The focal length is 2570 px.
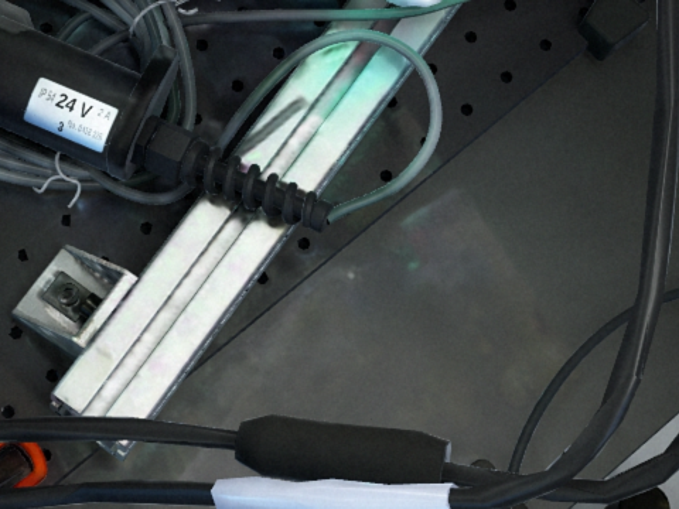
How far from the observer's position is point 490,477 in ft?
1.803

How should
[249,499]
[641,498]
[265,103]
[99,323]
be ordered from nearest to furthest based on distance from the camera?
[249,499] → [641,498] → [99,323] → [265,103]

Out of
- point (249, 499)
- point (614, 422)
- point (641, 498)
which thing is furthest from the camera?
point (641, 498)

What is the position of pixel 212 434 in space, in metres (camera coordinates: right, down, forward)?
(-0.028, 0.039, 0.559)

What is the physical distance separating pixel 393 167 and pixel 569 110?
0.092 m

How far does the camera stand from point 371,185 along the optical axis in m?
1.170

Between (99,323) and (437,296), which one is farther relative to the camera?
(437,296)

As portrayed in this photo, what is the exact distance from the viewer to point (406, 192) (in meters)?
1.171

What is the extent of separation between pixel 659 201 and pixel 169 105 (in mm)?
672

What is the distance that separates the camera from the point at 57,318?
3.706ft

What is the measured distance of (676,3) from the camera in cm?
51.4

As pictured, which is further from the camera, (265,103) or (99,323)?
(265,103)

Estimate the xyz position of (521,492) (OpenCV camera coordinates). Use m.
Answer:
(0.035, 0.046, 0.495)

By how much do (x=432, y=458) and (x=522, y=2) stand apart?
67.6 centimetres

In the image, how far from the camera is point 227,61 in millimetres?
1176

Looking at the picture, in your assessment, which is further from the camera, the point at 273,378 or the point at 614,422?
the point at 273,378

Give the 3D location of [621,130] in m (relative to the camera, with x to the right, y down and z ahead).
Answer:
(0.132, -0.058, 1.205)

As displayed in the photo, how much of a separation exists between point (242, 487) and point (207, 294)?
1.910 feet

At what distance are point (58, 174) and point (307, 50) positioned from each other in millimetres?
123

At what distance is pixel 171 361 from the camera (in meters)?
1.100

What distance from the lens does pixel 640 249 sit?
3.909ft

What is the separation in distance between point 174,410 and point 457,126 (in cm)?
18.5

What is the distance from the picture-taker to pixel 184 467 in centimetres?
114.1
